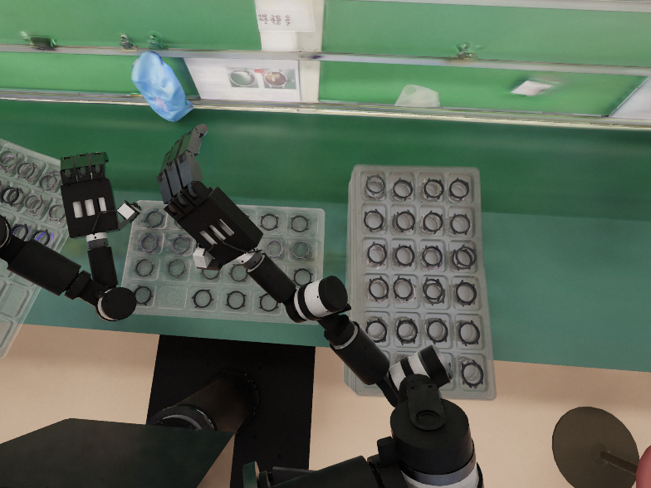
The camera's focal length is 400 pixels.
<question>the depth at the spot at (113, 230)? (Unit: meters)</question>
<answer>0.864 m.</answer>
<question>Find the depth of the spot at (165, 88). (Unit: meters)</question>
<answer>0.983 m.</answer>
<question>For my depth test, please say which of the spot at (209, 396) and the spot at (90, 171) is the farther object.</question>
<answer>The spot at (209, 396).</answer>
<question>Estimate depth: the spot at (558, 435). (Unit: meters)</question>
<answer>1.780 m.</answer>
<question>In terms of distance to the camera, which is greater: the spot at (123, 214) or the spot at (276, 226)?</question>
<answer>The spot at (276, 226).</answer>
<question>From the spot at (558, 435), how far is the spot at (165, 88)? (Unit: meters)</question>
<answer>1.985 m.</answer>
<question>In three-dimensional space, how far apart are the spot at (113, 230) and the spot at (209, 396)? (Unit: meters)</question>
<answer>0.472 m.</answer>
